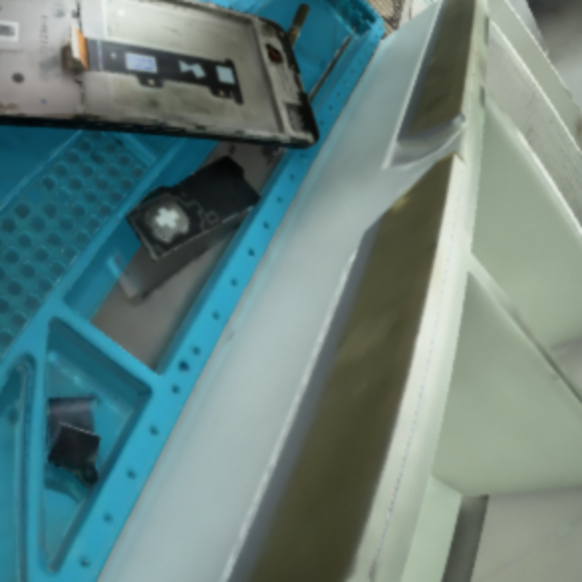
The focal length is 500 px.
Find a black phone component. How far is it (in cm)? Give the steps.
Pixel: (183, 205)
Endpoints: (179, 182), (206, 232)
Apparent size = √((206 - 179)² + (232 - 182)²) = 57 px
Actual size ≈ 2.1 cm
Depth = focal length × actual size / apparent size = 500 × 2.1 / 57 = 18.4 cm
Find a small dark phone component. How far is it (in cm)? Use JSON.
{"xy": [86, 414], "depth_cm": 13.3}
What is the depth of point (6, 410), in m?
0.120
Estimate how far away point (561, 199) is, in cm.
19.0
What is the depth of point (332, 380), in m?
0.101
